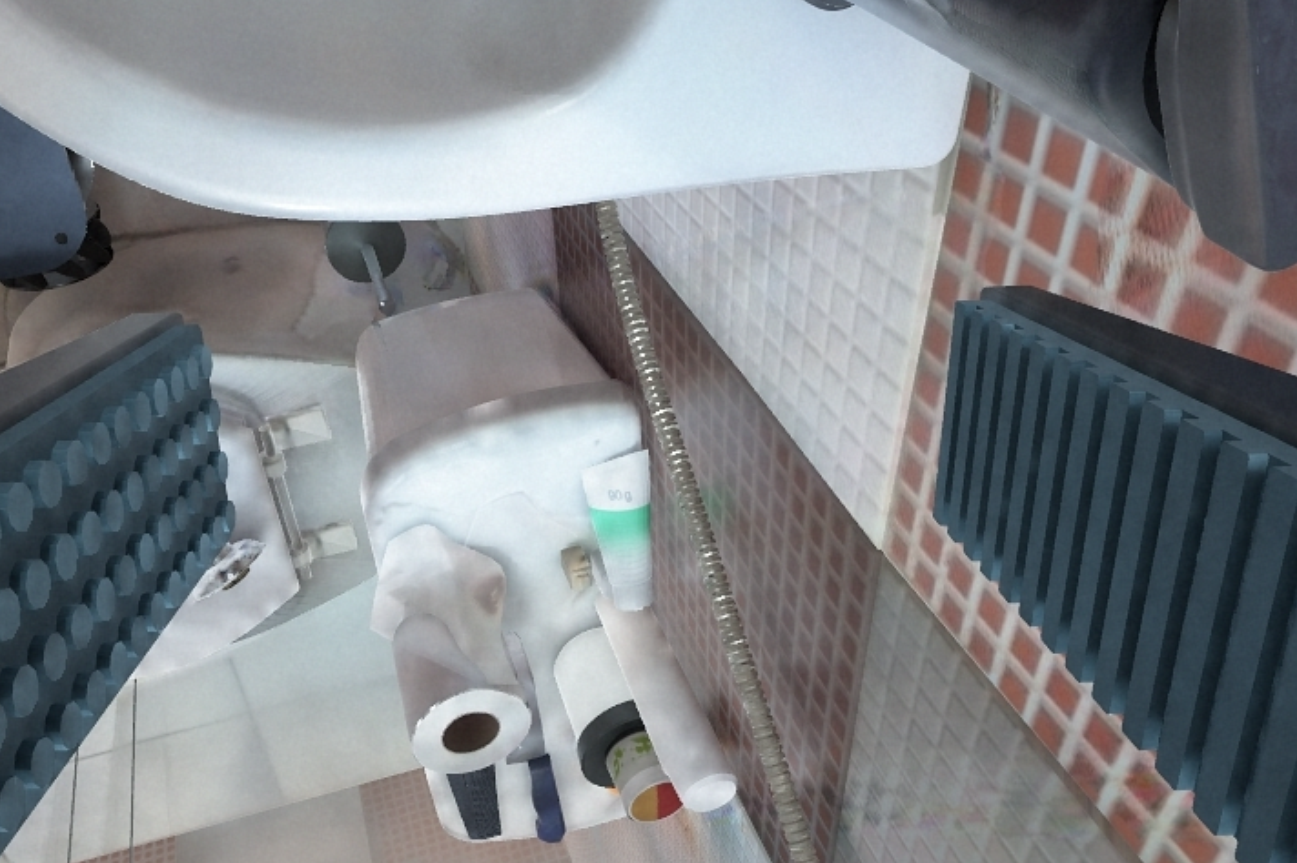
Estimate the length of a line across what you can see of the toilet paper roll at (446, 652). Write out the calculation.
Actual size ≈ 19.4 cm
Opposite edges: (423, 524), (469, 771)
Size in the image = √((469 − 423)² + (771 − 524)²) = 251 px
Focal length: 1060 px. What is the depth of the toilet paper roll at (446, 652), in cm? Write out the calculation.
Depth = focal length × actual size ÷ size in the image = 1060 × 19.4 ÷ 251 = 81.9 cm
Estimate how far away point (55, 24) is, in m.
0.29
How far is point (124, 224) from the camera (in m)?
1.39
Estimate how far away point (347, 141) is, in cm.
31.7
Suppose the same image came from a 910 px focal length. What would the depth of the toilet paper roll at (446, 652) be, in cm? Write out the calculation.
Depth = focal length × actual size ÷ size in the image = 910 × 19.4 ÷ 251 = 70.3 cm
